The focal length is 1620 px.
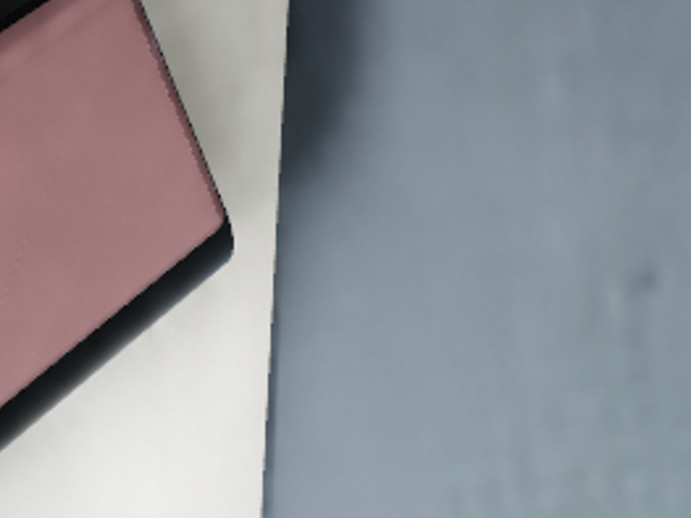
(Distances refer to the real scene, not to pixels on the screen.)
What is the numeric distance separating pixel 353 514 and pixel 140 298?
0.033 m

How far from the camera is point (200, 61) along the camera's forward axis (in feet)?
0.384

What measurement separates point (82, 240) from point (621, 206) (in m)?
0.047

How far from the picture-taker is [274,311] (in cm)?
12.5

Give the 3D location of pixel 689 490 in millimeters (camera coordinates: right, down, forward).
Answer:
(28, 19, 130)

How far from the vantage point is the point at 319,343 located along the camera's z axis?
125 millimetres

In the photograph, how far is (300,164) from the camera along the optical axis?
4.82 inches

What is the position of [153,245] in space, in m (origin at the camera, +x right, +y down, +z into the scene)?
(-0.012, -0.001, 0.100)

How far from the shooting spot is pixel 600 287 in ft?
0.414

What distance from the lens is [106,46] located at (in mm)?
93

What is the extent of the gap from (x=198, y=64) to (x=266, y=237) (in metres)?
0.014

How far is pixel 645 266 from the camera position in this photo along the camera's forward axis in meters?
0.126

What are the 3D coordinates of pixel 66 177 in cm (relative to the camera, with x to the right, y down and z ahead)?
(-1.6, -0.5, 9.4)

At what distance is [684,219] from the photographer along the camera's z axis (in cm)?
12.5

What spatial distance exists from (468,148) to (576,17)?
1.3cm

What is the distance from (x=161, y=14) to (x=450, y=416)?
0.038 meters

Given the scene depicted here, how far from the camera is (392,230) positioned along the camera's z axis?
0.407 feet
